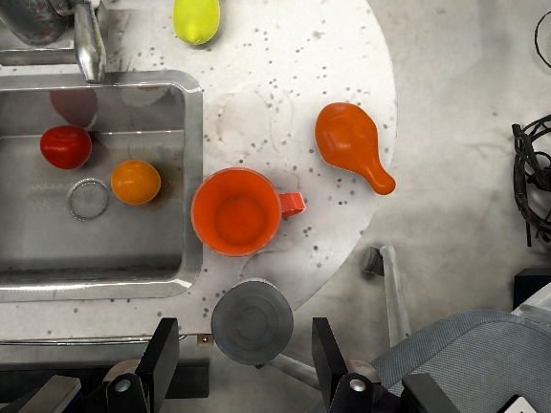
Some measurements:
Of the grey cylinder at x=241, y=317 and the tap lever at x=95, y=57, the one in front from the camera's view is the grey cylinder.
Between the orange fruit at x=145, y=180 and the orange-red cup at x=240, y=205, the object deeper in the scene is the orange fruit.
In this photo, of pixel x=412, y=13 and the red tomato at x=59, y=145, the one closer to the camera is the red tomato at x=59, y=145.
Seen from the camera, pixel x=410, y=258 lies at a depth of 31.6 inches.
The camera is separated from pixel x=428, y=147 by 34.1 inches.
In this image, the depth of pixel x=417, y=136 is roughly 34.3 inches.
